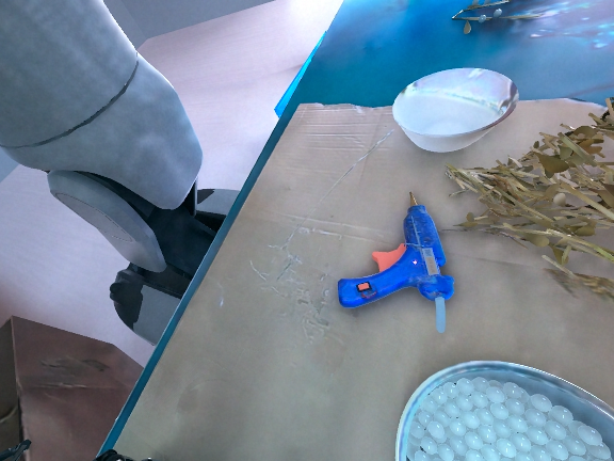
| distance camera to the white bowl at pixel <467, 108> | 36.6 cm. |
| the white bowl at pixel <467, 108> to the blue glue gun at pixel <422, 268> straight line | 23.4 cm. |
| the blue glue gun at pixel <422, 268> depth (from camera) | 26.2 cm. |
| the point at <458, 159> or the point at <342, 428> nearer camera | The point at <342, 428>. |
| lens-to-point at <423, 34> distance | 52.5 cm. |
